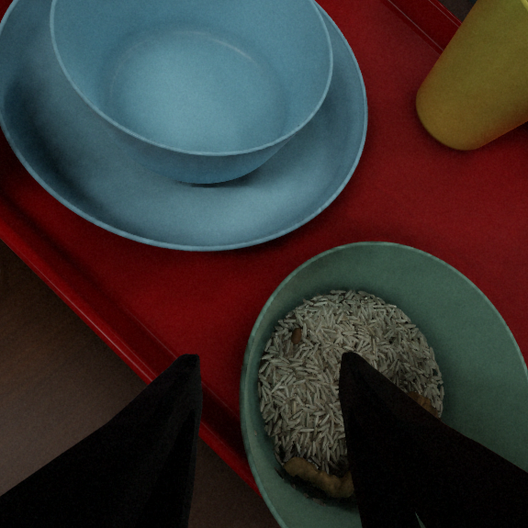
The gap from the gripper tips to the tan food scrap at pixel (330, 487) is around 87 mm.
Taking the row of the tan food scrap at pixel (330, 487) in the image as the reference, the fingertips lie above it.
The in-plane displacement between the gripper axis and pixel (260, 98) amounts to 2 mm left and 60 mm up.
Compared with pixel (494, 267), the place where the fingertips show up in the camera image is lower.
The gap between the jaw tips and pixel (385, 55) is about 244 mm.
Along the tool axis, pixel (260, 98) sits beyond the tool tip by 156 mm.
